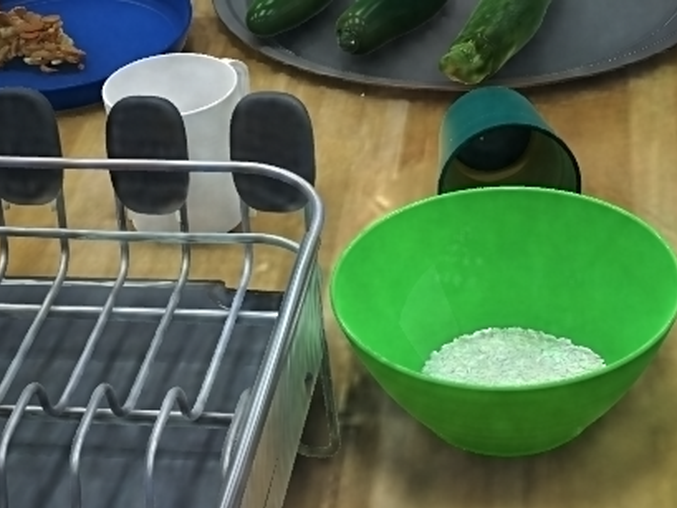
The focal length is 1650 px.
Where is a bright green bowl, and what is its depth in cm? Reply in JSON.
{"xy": [527, 272], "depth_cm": 81.4}
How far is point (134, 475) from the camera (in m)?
0.715
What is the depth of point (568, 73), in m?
1.018
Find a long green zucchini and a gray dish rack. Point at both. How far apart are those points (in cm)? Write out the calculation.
Long green zucchini: pixel (502, 38), depth: about 101.0 cm
Gray dish rack: pixel (118, 436), depth: about 74.0 cm
Difference across the image: about 29.6 cm
Depth difference = 101.0 - 74.0 = 27.0 cm
Total distance = sqrt(difference across the image^2 + depth difference^2) = sqrt(29.6^2 + 27.0^2) = 40.1 cm
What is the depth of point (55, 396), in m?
0.769
